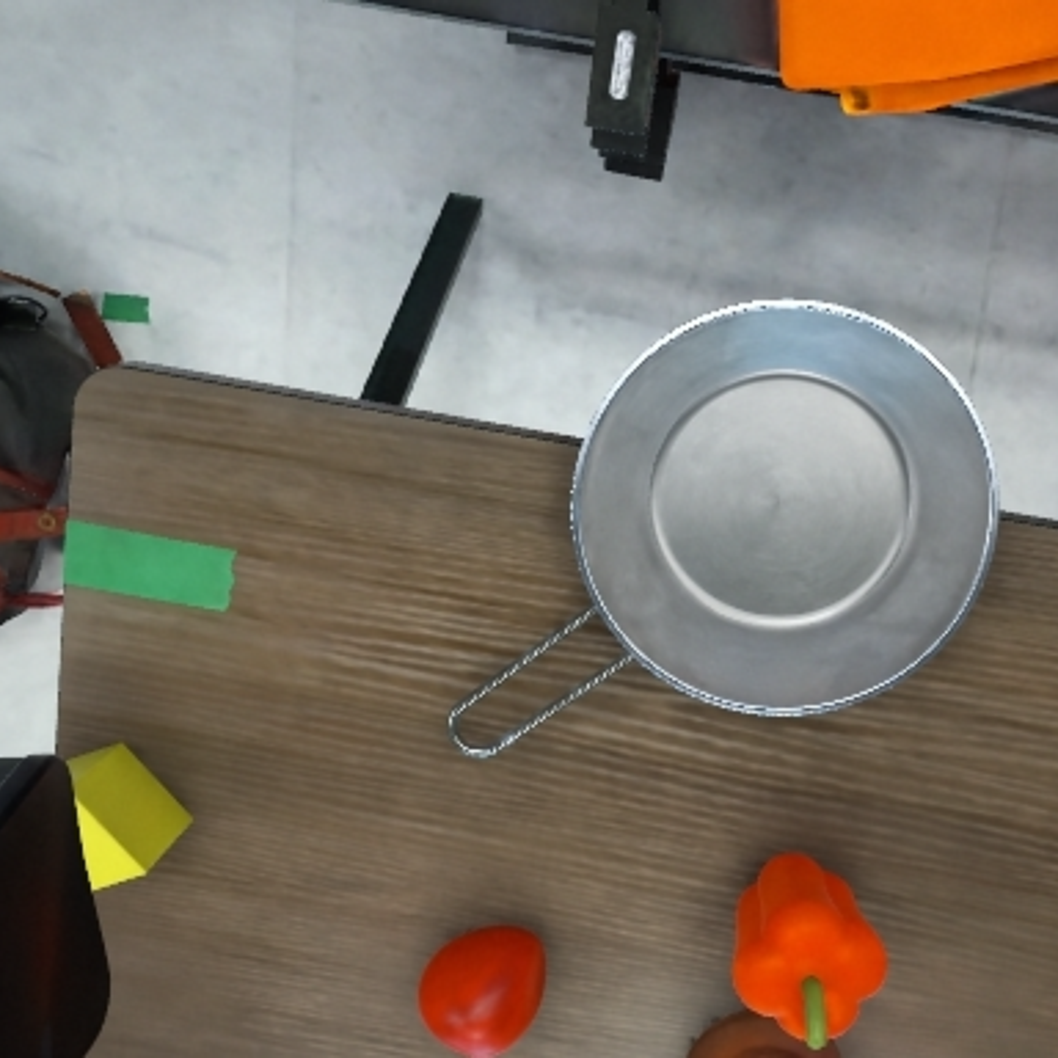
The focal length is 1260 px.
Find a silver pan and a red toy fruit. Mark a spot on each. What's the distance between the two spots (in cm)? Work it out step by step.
Silver pan: pixel (797, 491), depth: about 42.8 cm
Red toy fruit: pixel (475, 990), depth: about 44.2 cm
Difference in the image plane: about 20.6 cm
Depth difference = 44.2 - 42.8 = 1.4 cm
Distance = sqrt(difference in the image plane^2 + depth difference^2) = sqrt(20.6^2 + 1.4^2) = 20.6 cm
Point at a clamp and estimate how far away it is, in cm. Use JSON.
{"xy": [624, 42], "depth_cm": 35.1}
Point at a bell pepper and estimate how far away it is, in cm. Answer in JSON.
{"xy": [786, 979], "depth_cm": 40.9}
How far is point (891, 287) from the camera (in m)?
1.089
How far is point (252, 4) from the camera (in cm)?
107.3
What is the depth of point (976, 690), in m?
0.442
